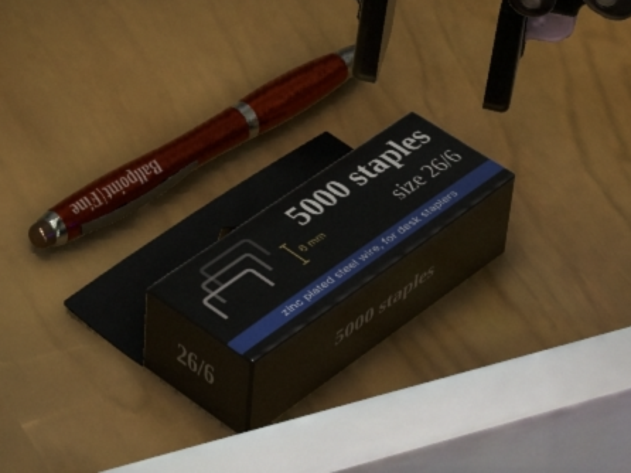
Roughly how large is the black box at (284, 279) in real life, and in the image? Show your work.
True size ≈ 11.4 cm
Endpoints: (152, 372), (472, 148)
Size in the image = √((472 − 152)² + (372 − 148)²) = 391 px
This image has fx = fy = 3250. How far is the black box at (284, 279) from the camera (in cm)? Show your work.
Depth = focal length × true size / size in the image = 3250 × 11.4 / 391 = 94.8 cm
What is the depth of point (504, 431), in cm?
74.5
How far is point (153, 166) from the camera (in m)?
0.94
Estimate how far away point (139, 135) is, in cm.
96.7
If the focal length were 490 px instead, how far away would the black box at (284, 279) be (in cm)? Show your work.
Depth = focal length × true size / size in the image = 490 × 11.4 / 391 = 14.3 cm
